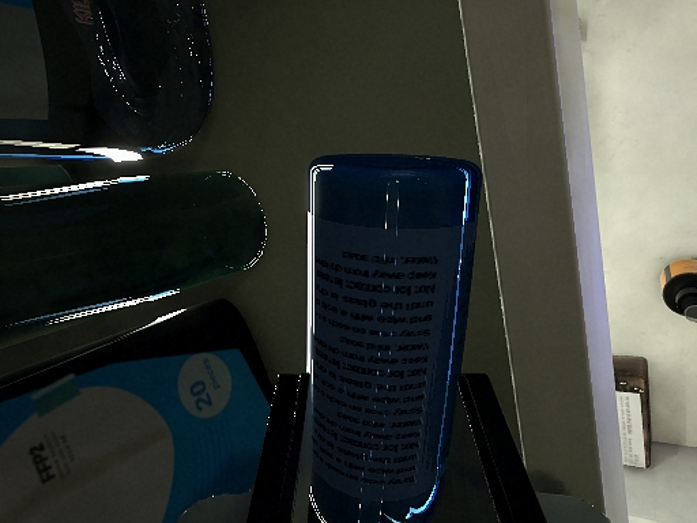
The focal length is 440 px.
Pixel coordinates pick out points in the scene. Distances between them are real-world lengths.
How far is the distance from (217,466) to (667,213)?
0.59 meters

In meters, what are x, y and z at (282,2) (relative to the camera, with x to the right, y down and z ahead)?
(-0.019, -0.076, 0.129)

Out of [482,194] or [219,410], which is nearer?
[482,194]

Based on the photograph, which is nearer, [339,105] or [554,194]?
[554,194]

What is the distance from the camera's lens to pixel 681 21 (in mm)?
481

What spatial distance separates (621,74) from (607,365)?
0.52 m

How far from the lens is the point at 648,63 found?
1.655ft

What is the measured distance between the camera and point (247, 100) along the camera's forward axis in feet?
0.48

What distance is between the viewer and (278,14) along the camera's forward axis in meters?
0.13

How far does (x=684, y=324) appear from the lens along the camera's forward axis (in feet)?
1.80

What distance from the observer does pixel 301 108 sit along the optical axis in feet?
0.44

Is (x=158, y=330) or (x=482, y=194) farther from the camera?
(x=158, y=330)

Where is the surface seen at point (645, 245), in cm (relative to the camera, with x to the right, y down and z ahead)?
(37.1, -2.0, 55.0)

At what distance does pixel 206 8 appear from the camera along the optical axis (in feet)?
0.47

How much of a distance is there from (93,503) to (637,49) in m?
0.64

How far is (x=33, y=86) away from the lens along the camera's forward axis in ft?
0.34

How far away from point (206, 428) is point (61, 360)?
4.8 centimetres

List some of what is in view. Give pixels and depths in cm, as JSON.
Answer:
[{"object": "green bottle", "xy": [219, 226], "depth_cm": 13.6}, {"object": "blue spray bottle", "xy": [388, 342], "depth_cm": 7.7}]
